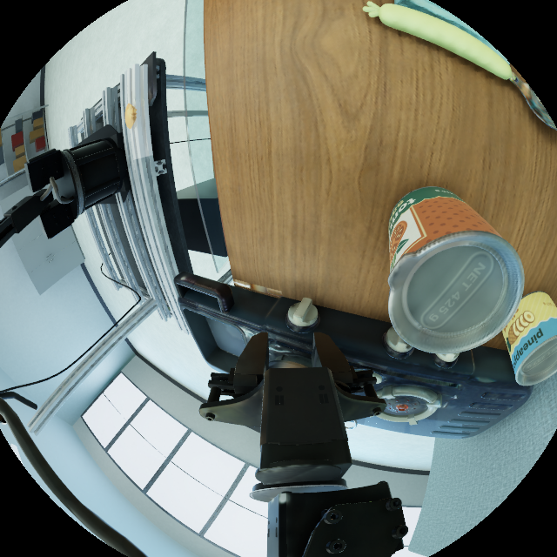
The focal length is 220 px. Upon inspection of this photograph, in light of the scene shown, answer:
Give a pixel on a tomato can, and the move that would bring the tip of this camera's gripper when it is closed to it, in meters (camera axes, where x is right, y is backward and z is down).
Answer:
(471, 287), offset (0.075, 0.090, -0.045)

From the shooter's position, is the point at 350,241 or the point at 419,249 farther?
the point at 350,241

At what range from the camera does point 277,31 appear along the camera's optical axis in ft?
0.279

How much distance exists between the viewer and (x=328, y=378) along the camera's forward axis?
8.0 centimetres

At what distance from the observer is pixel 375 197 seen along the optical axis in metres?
0.137

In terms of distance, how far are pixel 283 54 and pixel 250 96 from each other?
0.043 metres

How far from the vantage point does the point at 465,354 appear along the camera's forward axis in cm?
14.1

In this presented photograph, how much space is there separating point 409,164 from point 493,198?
7.0 cm

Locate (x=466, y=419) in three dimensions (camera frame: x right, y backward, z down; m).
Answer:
(0.230, -0.154, 0.172)

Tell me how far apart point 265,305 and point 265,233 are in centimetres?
7.5

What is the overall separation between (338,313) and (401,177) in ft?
0.437

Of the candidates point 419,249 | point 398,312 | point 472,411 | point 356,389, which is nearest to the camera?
point 419,249

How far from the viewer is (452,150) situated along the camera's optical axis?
0.302 ft

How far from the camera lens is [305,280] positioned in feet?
0.674

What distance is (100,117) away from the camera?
23.3 cm

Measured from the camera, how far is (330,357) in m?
0.123

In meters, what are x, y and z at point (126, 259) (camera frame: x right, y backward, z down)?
(-0.334, -0.398, -0.041)

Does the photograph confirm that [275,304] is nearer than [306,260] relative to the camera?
No
